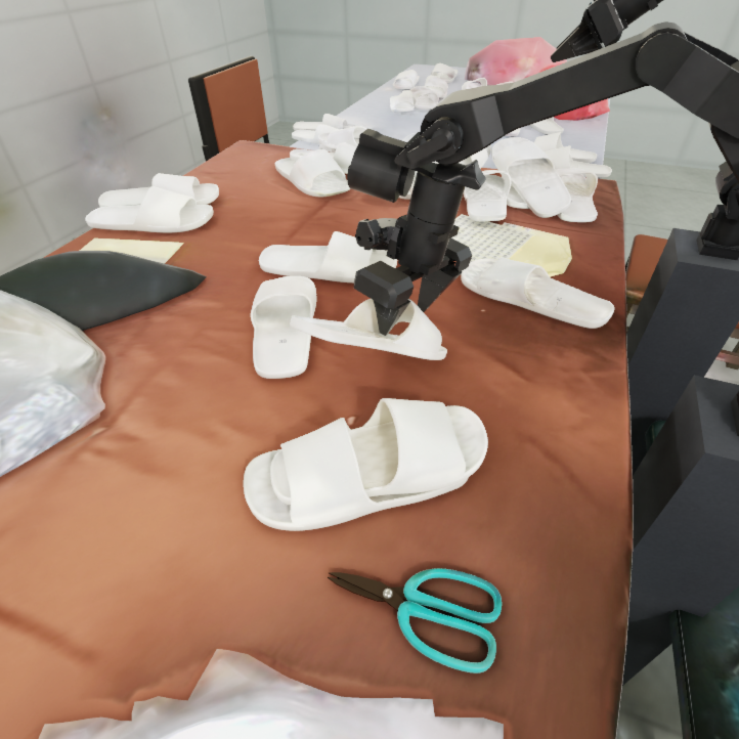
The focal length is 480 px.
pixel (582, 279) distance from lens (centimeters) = 82.5
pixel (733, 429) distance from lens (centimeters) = 58.0
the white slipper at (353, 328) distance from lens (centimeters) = 63.1
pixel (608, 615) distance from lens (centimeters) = 42.3
